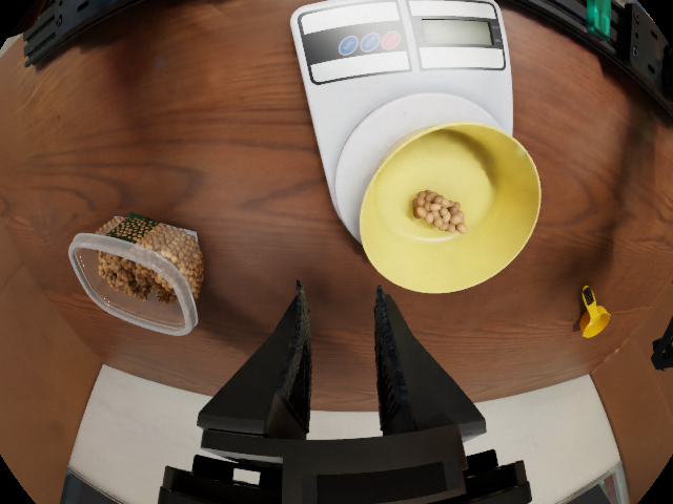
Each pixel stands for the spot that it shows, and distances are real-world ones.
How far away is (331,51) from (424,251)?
0.161m

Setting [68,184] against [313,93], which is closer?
[313,93]

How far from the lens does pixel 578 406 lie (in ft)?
1.613

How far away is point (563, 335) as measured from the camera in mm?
387

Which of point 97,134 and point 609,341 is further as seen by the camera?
point 609,341

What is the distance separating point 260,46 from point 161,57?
0.090 metres

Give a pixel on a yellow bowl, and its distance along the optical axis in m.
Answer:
[506,173], 0.155 m

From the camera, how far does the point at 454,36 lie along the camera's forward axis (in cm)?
13.3

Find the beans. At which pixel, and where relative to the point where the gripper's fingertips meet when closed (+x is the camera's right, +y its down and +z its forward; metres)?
(195,278), offset (-0.149, 0.003, 0.121)

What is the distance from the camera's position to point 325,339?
0.370m

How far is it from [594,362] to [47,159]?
130.5cm

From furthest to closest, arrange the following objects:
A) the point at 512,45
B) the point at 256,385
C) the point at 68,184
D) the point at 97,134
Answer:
the point at 68,184 > the point at 97,134 > the point at 512,45 > the point at 256,385

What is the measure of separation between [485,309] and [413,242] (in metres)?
0.205

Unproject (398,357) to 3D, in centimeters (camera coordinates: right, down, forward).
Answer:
(2.1, 3.5, 8.4)

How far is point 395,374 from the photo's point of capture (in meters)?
0.078

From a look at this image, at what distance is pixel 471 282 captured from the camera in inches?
7.07

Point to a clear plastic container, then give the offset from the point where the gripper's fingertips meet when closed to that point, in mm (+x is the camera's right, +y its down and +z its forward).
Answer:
(104, 294), offset (-286, 28, 111)

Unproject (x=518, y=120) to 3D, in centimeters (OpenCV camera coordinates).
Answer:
(15.8, -11.4, 17.8)

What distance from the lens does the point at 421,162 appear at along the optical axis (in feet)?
0.560

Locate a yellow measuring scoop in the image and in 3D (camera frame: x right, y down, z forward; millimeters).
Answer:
(593, 315), at (448, 111, 311)

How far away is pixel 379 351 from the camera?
116 mm
